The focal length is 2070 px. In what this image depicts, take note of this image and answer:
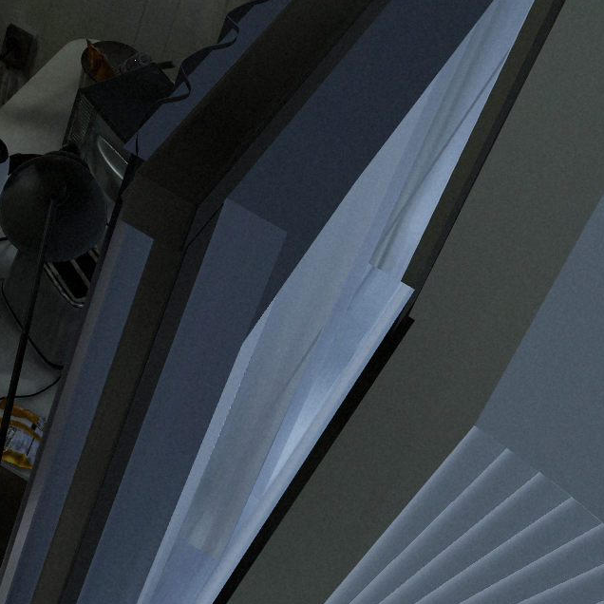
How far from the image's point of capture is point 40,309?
415.2cm

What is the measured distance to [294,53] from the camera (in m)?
2.428

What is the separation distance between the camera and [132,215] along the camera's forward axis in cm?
226.6

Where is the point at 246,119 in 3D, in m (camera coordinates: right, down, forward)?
(-0.062, -0.205, 2.329)

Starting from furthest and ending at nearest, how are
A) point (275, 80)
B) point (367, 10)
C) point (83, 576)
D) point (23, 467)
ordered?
point (23, 467) → point (83, 576) → point (367, 10) → point (275, 80)

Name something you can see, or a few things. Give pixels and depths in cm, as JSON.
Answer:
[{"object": "black floor lamp", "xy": [42, 198], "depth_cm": 363.8}]

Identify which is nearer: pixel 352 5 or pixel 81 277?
pixel 352 5

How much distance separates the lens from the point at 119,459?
262.0 centimetres

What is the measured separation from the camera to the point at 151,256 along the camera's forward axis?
2.320m

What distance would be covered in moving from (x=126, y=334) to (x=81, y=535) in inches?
15.22

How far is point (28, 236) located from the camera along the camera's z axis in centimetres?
368.6

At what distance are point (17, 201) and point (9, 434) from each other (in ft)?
1.846

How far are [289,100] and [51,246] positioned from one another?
1.385 metres

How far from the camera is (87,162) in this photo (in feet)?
14.848

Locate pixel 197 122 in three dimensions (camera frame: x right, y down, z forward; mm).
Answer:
(-116, -199, 2302)

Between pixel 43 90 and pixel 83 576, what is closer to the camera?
pixel 83 576

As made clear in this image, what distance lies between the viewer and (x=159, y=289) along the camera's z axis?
2346 millimetres

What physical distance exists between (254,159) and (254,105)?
64 mm
